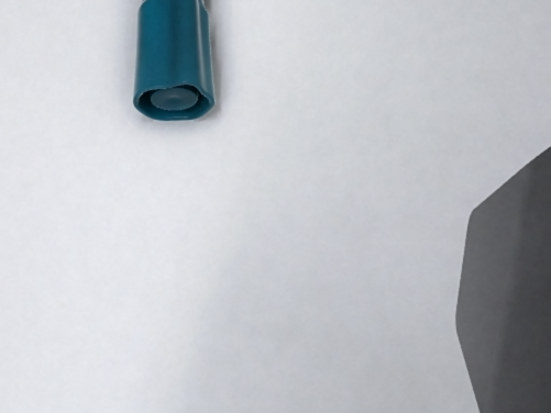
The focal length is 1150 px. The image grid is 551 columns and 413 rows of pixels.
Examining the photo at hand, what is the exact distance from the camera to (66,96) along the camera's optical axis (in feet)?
0.855

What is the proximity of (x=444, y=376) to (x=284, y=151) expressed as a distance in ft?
0.199

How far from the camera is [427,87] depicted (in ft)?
0.872

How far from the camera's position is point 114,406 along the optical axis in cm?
23.2

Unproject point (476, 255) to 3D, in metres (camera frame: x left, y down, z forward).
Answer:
(-0.016, 0.004, 0.092)

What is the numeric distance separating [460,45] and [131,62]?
0.251ft

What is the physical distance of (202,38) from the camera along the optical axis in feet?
0.834

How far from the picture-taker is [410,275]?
0.809 feet

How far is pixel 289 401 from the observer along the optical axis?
234 millimetres

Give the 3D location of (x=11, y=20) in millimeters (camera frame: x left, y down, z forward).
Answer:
(62, -44, 268)

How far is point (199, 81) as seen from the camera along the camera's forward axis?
24.5cm

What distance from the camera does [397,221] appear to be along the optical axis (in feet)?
0.825

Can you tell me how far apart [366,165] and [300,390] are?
54mm

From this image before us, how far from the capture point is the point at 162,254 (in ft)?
0.806

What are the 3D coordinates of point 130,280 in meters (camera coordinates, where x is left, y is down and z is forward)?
(0.031, 0.016, 0.243)
